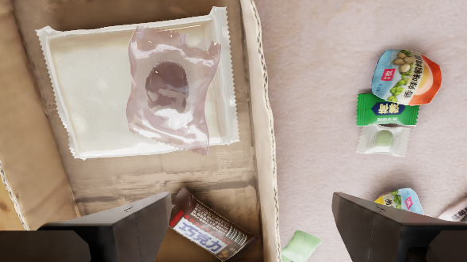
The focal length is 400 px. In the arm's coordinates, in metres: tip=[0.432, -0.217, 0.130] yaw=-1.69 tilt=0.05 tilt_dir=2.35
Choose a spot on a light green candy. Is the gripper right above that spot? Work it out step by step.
Light green candy: at (296, 252)
Where the gripper would land: (253, 124)
Gap right in the picture ≈ 0.041 m
Gap up in the picture ≈ -0.125 m
Picture right, in the arm's axes = (cos(yaw), sin(yaw)) = (cos(-1.69), sin(-1.69)) = (-0.119, -0.993)
Picture up, in the arm's axes = (-sin(yaw), cos(yaw)) = (0.993, -0.119)
Move = gap right · picture right + gap up · picture up = 0.041 · (-0.119, -0.993) + (-0.125) · (0.993, -0.119) = (-0.129, -0.026) m
Goal = tip + move = (0.432, -0.217) + (-0.129, -0.026) = (0.303, -0.243) m
Distance to move = √((-0.129)² + (-0.026)²) = 0.132 m
Lined up (within 0.02 m)? 0.132 ≥ 0.02, so no
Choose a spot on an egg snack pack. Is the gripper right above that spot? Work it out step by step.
Egg snack pack: at (417, 74)
Where the gripper would land: (253, 124)
Gap right in the picture ≈ 0.115 m
Gap up in the picture ≈ 0.043 m
Picture right, in the arm's axes = (cos(yaw), sin(yaw)) = (cos(-1.69), sin(-1.69)) = (-0.119, -0.993)
Picture up, in the arm's axes = (-sin(yaw), cos(yaw)) = (0.993, -0.119)
Move = gap right · picture right + gap up · picture up = 0.115 · (-0.119, -0.993) + 0.043 · (0.993, -0.119) = (0.029, -0.119) m
Goal = tip + move = (0.432, -0.217) + (0.029, -0.119) = (0.461, -0.336) m
Distance to move = √(0.029² + (-0.119)²) = 0.122 m
Lined up (within 0.02 m)? 0.122 ≥ 0.02, so no
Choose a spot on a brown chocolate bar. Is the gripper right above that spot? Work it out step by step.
Brown chocolate bar: at (187, 217)
Where the gripper would land: (253, 124)
Gap right in the picture ≈ -0.053 m
Gap up in the picture ≈ -0.075 m
Picture right, in the arm's axes = (cos(yaw), sin(yaw)) = (cos(-1.69), sin(-1.69)) = (-0.119, -0.993)
Picture up, in the arm's axes = (-sin(yaw), cos(yaw)) = (0.993, -0.119)
Move = gap right · picture right + gap up · picture up = -0.053 · (-0.119, -0.993) + (-0.075) · (0.993, -0.119) = (-0.068, 0.062) m
Goal = tip + move = (0.432, -0.217) + (-0.068, 0.062) = (0.364, -0.155) m
Distance to move = √((-0.068)² + 0.062²) = 0.092 m
Lined up (within 0.02 m)? 0.092 ≥ 0.02, so no
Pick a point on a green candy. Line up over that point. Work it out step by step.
Green candy: at (380, 144)
Where the gripper would land: (253, 124)
Gap right in the picture ≈ 0.098 m
Gap up in the picture ≈ -0.014 m
Picture right, in the arm's axes = (cos(yaw), sin(yaw)) = (cos(-1.69), sin(-1.69)) = (-0.119, -0.993)
Picture up, in the arm's axes = (-sin(yaw), cos(yaw)) = (0.993, -0.119)
Move = gap right · picture right + gap up · picture up = 0.098 · (-0.119, -0.993) + (-0.014) · (0.993, -0.119) = (-0.026, -0.096) m
Goal = tip + move = (0.432, -0.217) + (-0.026, -0.096) = (0.406, -0.313) m
Distance to move = √((-0.026)² + (-0.096)²) = 0.099 m
Lined up to begin with (within 0.02 m)? 0.099 ≥ 0.02, so no
